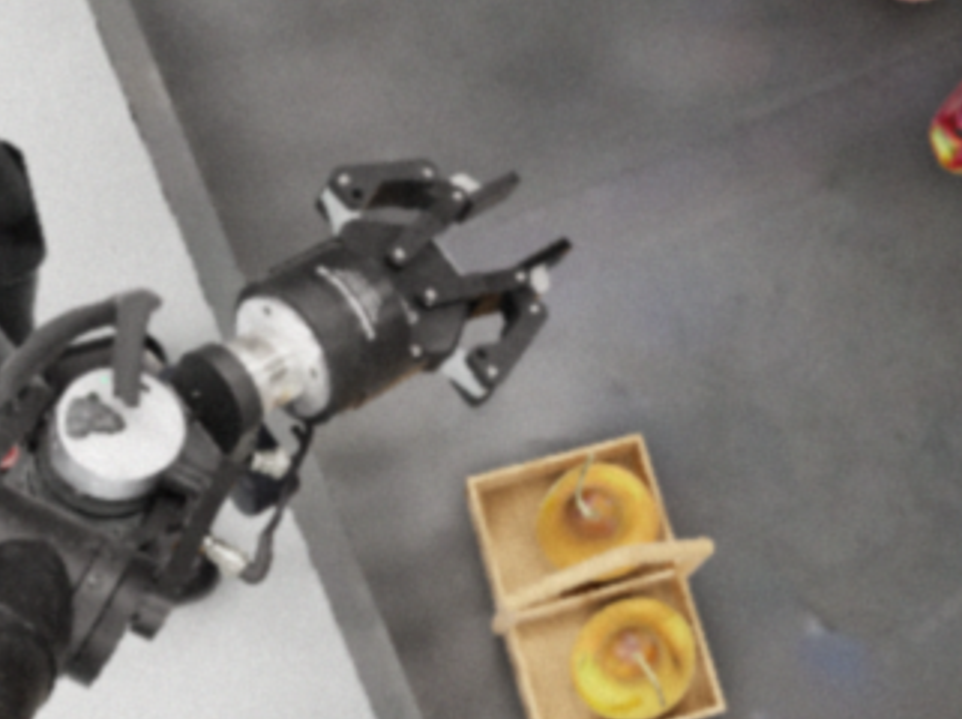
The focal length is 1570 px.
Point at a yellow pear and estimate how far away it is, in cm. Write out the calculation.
Location: (621, 666)
Edges: (570, 660), (695, 660)
Size in the image = 695 − 570 = 125 px
True size ≈ 7.6 cm
Distance = focal length × true size ÷ size in the image = 1570 × 7.6 ÷ 125 = 95.5 cm
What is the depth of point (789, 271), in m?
1.100
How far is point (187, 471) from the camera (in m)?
0.657
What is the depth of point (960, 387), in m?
1.092
